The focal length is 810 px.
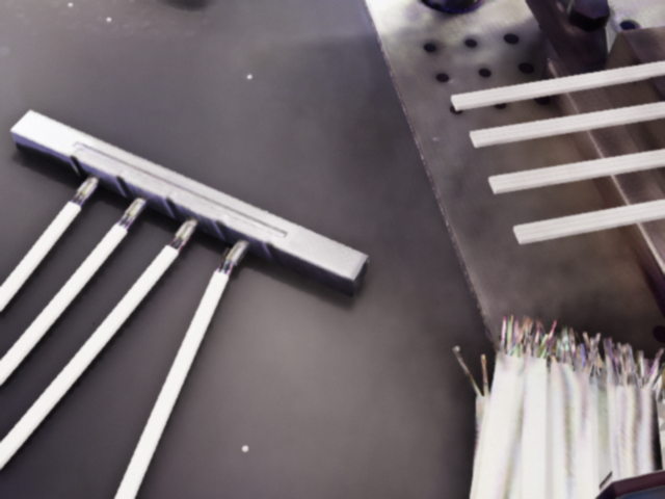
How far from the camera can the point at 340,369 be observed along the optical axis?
0.354m

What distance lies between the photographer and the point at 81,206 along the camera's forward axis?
387 mm

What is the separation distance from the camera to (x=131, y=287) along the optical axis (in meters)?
0.372

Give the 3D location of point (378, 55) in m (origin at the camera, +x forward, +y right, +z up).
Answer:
(0.472, 0.027, 0.114)

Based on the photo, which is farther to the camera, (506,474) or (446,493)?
(446,493)

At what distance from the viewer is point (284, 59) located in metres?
0.465

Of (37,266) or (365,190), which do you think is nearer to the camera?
(37,266)

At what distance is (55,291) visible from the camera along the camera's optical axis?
0.368 m

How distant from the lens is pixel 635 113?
0.382 metres

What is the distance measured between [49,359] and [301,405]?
0.365 feet

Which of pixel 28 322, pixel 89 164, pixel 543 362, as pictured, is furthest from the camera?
pixel 89 164

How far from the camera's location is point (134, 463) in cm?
31.9

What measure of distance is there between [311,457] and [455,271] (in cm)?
11.6

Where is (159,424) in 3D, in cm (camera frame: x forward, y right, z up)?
(32.8, -7.0, -7.1)

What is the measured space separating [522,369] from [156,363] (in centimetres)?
15.5

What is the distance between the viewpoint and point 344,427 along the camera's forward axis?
1.111ft

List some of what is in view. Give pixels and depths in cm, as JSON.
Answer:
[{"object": "silver metal bar", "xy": [153, 189], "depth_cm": 38.6}, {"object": "white cable", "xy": [525, 92], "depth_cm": 38.8}]

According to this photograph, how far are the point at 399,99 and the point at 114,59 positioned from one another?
0.163 m
